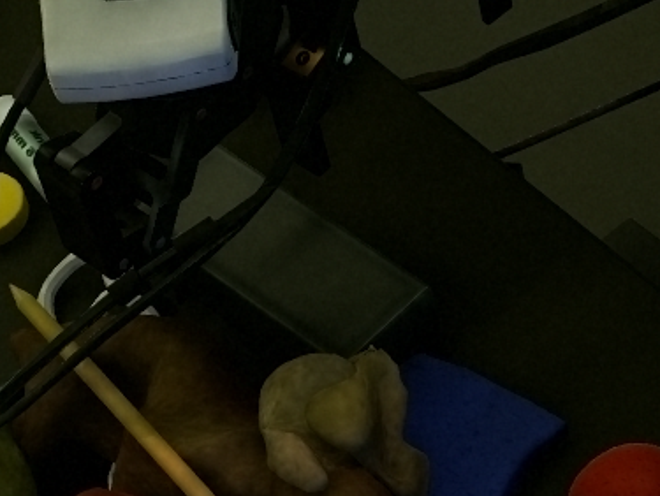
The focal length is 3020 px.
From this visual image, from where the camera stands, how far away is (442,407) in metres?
1.160

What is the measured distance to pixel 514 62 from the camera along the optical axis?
7.444 ft

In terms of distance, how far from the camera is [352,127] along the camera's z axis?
1.277 metres

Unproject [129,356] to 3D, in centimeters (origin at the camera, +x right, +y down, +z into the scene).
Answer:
(-7.6, 4.1, 114.9)

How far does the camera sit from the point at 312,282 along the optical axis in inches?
46.81

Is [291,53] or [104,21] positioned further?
[291,53]

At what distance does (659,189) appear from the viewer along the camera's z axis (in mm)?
2170

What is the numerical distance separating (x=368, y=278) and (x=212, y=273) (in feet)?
0.209

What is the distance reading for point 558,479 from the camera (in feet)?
3.768

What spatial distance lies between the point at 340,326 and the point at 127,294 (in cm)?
11.2

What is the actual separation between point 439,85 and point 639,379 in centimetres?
27.0

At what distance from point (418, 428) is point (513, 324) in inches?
2.73

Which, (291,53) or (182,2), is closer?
(182,2)

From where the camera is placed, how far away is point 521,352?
1.189 metres

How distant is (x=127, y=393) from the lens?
1.154 metres

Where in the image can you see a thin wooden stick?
(94, 379)

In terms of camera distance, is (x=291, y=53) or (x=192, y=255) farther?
(x=291, y=53)

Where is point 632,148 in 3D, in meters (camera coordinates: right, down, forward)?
(0.220, -0.072, 2.197)
